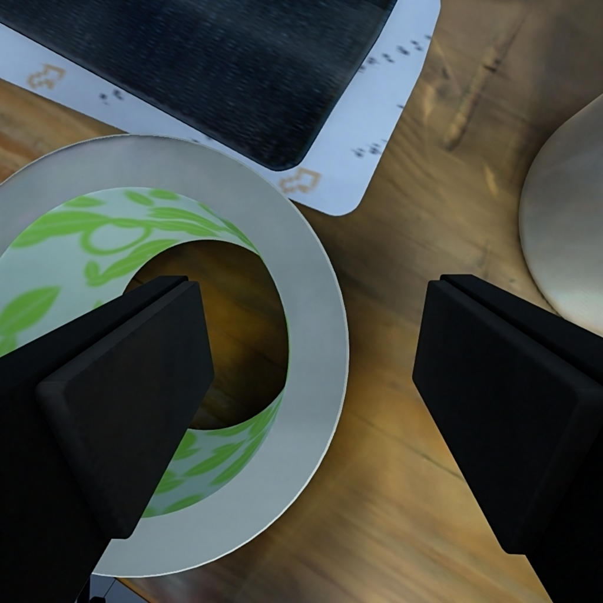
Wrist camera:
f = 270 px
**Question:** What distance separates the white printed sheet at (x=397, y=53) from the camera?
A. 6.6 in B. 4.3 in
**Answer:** B. 4.3 in

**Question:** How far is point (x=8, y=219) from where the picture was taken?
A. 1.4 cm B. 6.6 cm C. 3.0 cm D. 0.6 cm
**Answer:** B. 6.6 cm

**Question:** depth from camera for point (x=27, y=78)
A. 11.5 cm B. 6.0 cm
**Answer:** A. 11.5 cm

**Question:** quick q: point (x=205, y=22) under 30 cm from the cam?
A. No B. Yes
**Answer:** B. Yes

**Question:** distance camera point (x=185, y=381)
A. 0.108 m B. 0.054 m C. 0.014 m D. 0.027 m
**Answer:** B. 0.054 m

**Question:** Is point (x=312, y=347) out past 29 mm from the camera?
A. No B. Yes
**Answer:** B. Yes

